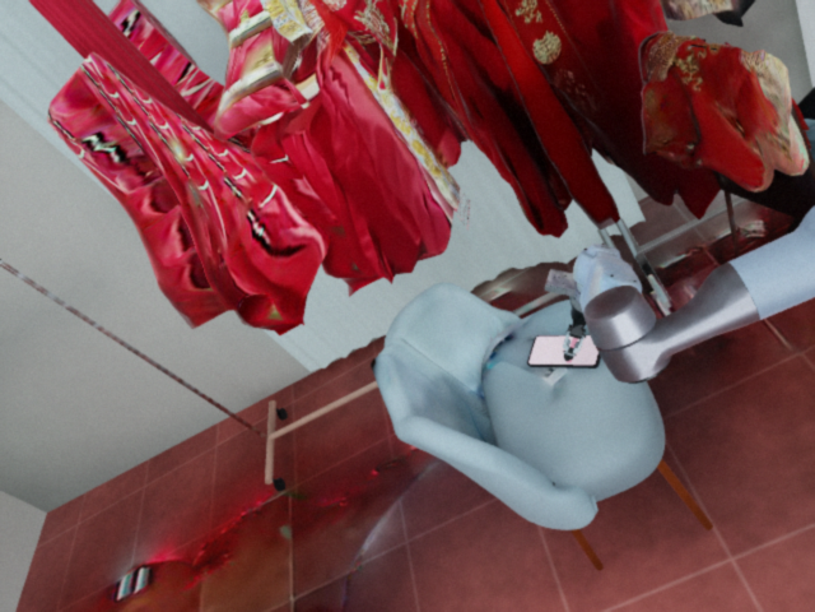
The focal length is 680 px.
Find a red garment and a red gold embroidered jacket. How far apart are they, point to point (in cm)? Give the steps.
Red garment: pixel (375, 204), depth ≈ 155.7 cm
Red gold embroidered jacket: pixel (703, 119), depth ≈ 136.5 cm
Difference in the image plane ≈ 68.7 cm
Depth difference = 155.7 - 136.5 = 19.2 cm
Total distance = √(difference in the image plane² + depth difference²) = √(68.7² + 19.2²) = 71.3 cm
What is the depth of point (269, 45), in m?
1.24
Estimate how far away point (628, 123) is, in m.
1.64
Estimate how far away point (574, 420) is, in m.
1.46
